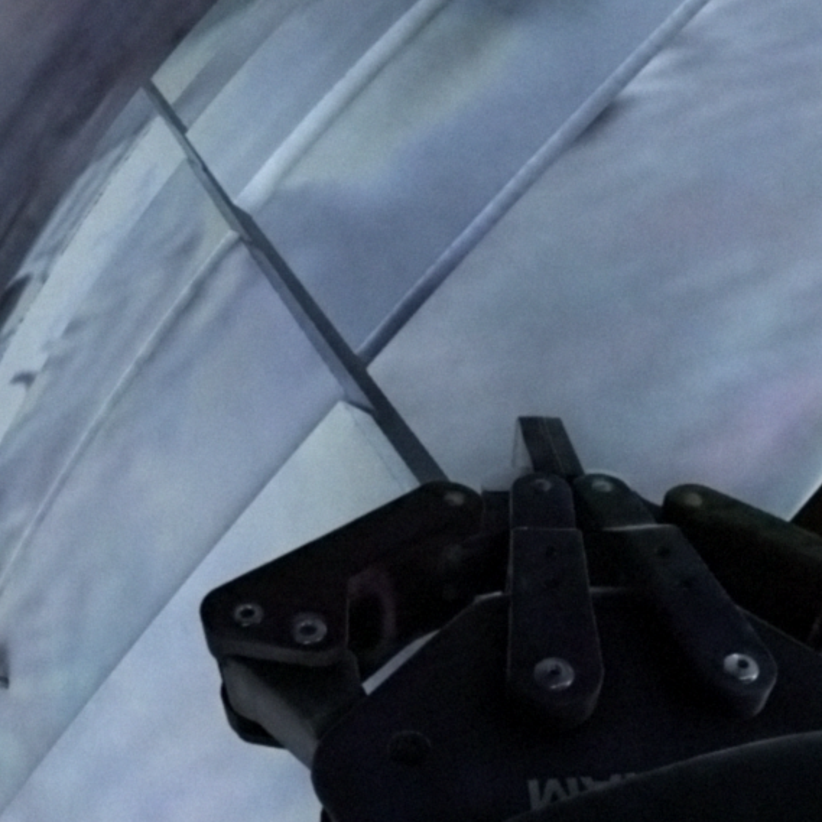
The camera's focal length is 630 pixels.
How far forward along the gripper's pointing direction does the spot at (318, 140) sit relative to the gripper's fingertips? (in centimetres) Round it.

17 centimetres in the pointing direction.

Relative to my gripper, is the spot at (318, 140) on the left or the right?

I'd say left.

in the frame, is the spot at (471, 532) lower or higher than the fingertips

The spot at (471, 532) is lower in the frame.

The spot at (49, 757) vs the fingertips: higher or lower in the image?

In the image, the spot at (49, 757) appears lower than the fingertips.

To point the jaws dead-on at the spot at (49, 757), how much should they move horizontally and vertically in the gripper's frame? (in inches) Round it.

Go 9 inches left and 8 inches down.

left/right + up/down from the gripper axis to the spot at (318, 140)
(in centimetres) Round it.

Move the gripper 9 centimetres left and 9 centimetres up.

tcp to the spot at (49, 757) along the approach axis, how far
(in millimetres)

About 13 millimetres.

